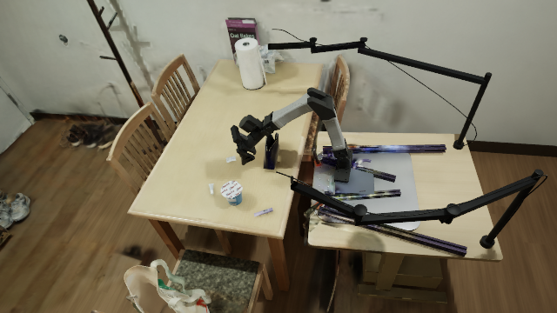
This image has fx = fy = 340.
Check the length of the paper towel roll. Give it in m. Answer: 0.31 m.
Which is farther out, the chair at pixel (167,116) or the canvas tote bag at pixel (156,295)? Answer: The chair.
Hey, how wide's the paper towel roll, in m? Answer: 0.14 m.
How far is the paper towel roll at pixel (251,74) located from the canvas tote bag at pixel (156,295), in m? Answer: 1.31 m.
farther from camera: the paper towel roll or the blue cup at pixel (232,189)? Answer: The paper towel roll.
